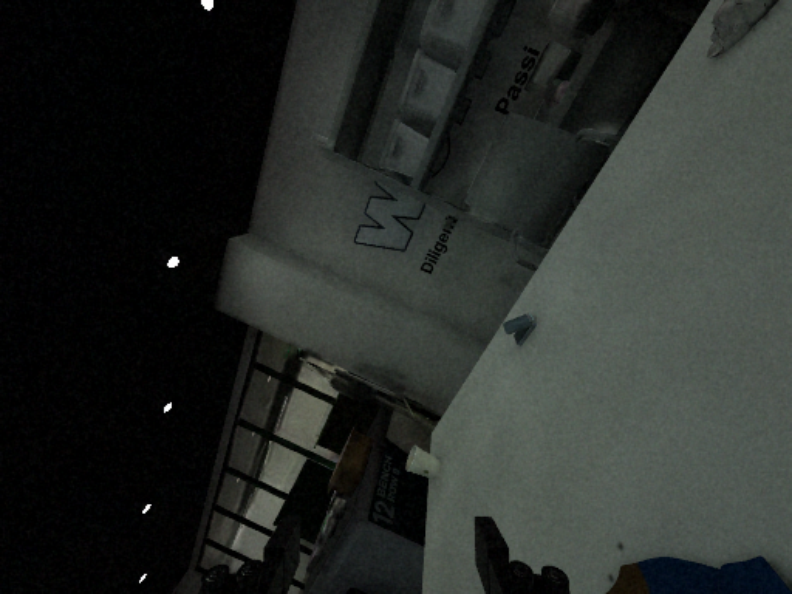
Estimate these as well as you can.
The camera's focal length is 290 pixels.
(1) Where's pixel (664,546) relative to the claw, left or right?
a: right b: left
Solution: a
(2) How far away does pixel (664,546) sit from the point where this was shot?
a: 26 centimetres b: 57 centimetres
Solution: a
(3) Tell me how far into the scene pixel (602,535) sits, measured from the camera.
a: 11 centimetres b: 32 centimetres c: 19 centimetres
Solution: b
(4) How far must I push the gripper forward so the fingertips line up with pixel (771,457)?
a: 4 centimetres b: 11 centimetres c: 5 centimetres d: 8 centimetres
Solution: b
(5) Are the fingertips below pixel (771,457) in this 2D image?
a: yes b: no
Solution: a
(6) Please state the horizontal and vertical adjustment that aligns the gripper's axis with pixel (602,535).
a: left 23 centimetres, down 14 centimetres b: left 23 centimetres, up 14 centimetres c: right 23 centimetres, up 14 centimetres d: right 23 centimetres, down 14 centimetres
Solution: d
